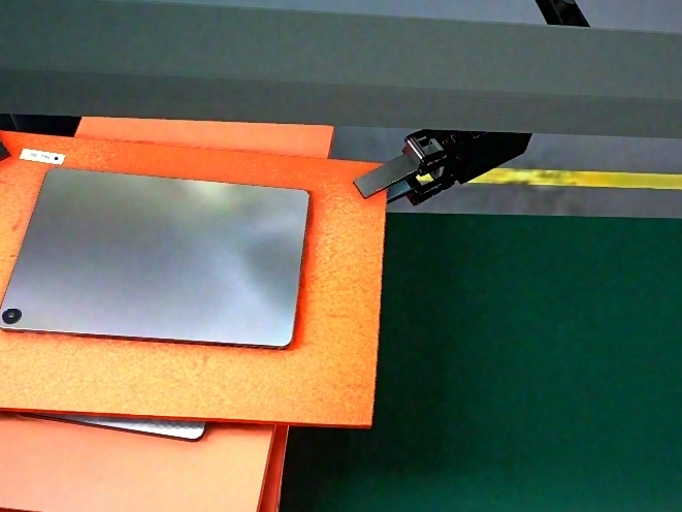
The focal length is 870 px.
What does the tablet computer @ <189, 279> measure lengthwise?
0.252 meters
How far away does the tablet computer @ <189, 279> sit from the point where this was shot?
0.797 meters
